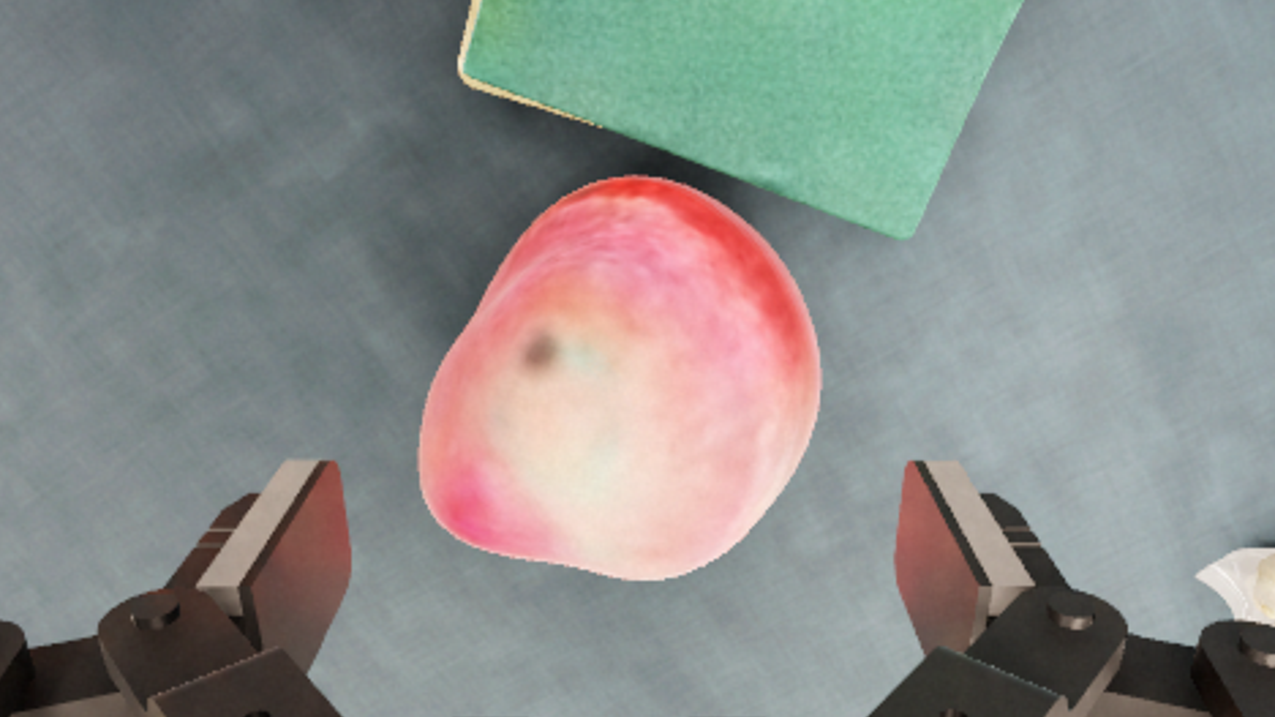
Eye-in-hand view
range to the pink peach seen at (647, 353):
0.17 m
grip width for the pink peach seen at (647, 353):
0.07 m
